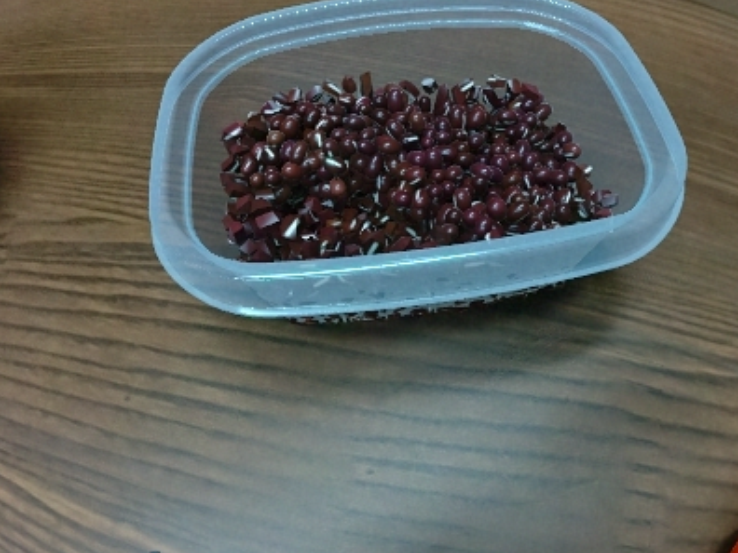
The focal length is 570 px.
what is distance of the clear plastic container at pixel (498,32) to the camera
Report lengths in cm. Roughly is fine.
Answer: 20
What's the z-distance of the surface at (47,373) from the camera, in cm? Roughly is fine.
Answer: 21
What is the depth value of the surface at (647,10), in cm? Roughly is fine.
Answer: 30
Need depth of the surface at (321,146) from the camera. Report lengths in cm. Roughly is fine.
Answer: 20
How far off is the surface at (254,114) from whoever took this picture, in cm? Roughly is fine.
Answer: 21
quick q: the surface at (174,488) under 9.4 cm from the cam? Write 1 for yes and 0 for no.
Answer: 0
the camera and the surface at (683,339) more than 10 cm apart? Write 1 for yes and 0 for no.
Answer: 1
